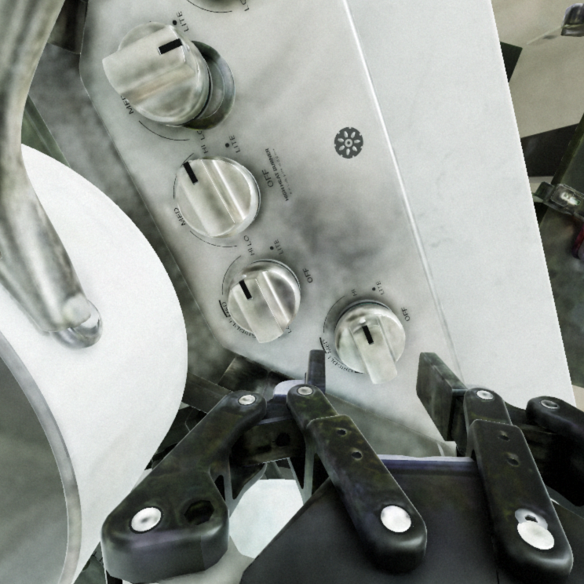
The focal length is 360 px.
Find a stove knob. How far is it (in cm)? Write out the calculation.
Pixel: (202, 198)
Opposite edges: (207, 156), (227, 237)
Span in pixels = √((227 - 207)² + (237 - 156)²) = 83 px
Real span ≈ 4.2 cm
Distance from the camera = focal length × real span / span in pixels = 360 × 4.2 / 83 = 18.2 cm
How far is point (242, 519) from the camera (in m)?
0.192
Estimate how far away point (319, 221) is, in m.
0.217
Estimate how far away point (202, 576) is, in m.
0.069
